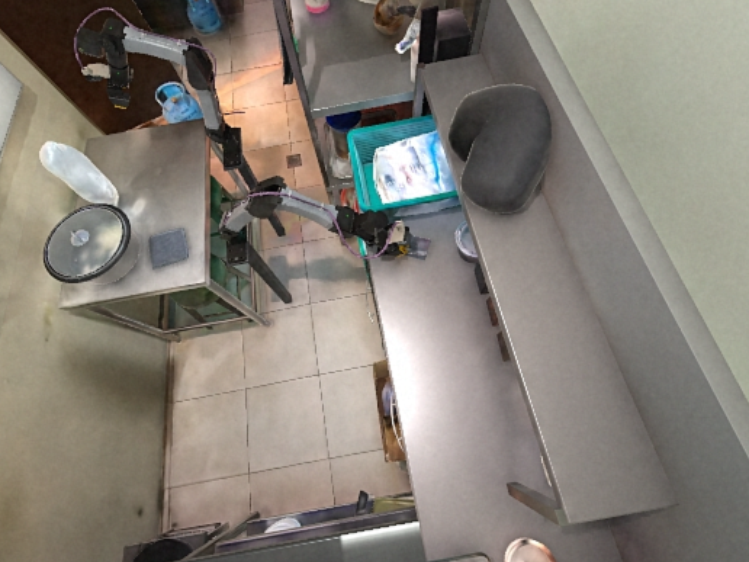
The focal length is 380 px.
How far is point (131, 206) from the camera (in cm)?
152.9
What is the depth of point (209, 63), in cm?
125.8
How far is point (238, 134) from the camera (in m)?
1.62
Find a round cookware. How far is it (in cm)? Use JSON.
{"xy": [82, 234], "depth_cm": 130.2}
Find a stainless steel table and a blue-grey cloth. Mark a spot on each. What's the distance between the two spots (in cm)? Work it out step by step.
Stainless steel table: pixel (150, 164), depth ≈ 160.5 cm
Blue-grey cloth: pixel (163, 246), depth ≈ 143.3 cm
Gap in the image plane ≈ 38.4 cm
Depth gap = 160.5 − 143.3 = 17.2 cm
Total distance = √(gap in the image plane² + depth gap²) = √(38.4² + 17.2²) = 42.1 cm
